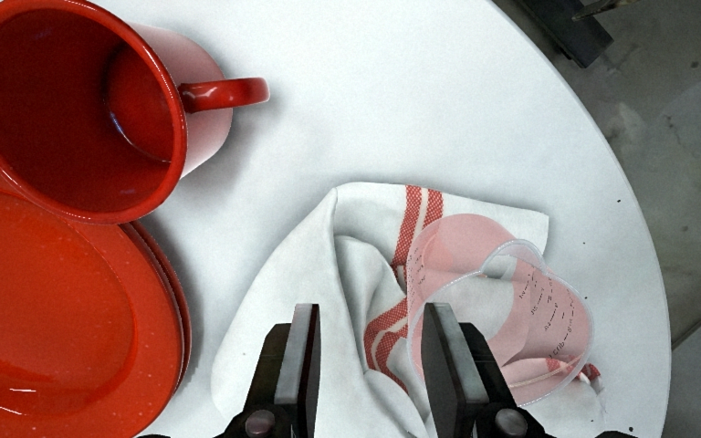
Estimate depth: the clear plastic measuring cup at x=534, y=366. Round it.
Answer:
Approx. 20 centimeters.
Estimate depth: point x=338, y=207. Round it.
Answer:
Approx. 23 centimeters.
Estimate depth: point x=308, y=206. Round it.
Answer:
Approx. 26 centimeters.
